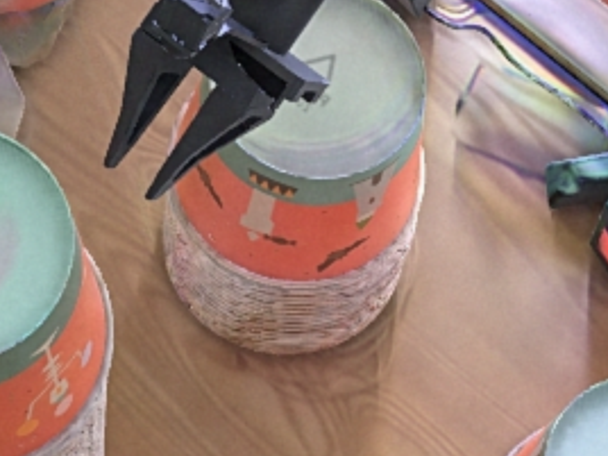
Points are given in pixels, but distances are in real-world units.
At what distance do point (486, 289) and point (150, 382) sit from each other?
23.9cm

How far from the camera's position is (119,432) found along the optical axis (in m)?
1.664

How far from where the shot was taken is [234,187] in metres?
1.503

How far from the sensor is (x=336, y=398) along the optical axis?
5.533 ft

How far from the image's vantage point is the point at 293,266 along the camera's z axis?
61.43 inches

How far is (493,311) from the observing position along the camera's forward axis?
1.721 m

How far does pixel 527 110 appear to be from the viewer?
1.783 metres

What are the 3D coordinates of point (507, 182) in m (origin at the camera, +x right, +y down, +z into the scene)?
(0.141, -0.031, 1.759)

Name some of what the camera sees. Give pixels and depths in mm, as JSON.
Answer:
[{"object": "orange paper cup", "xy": [12, 296], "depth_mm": 1227}]

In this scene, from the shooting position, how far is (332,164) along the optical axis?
1.473 meters

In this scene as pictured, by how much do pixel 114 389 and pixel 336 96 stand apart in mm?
299

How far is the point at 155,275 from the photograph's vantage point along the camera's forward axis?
5.608 ft

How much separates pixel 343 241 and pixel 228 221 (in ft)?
0.235

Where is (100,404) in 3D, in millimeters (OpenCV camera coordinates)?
(-113, 98, 1399)

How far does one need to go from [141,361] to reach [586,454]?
12.41 inches
